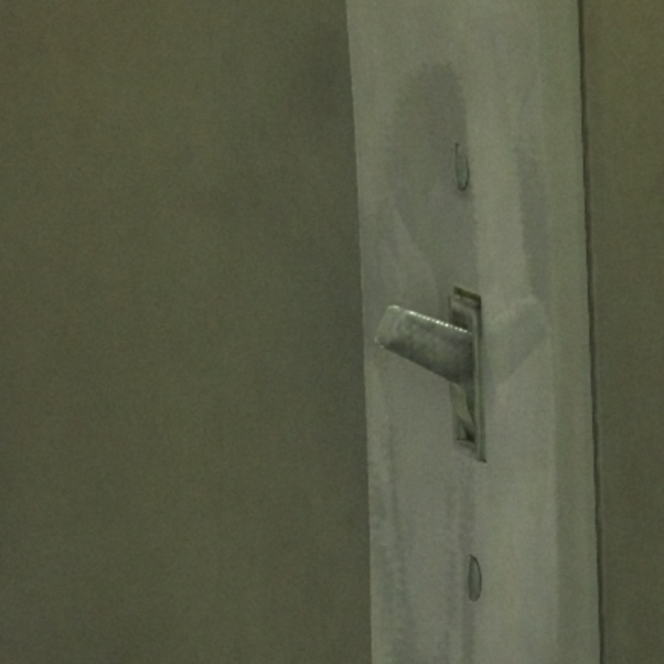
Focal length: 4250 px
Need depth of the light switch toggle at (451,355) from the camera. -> about 61.4cm
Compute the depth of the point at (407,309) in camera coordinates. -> about 61.6cm
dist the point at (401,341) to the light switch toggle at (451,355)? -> about 0.8cm
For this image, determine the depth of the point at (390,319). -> about 61.3cm
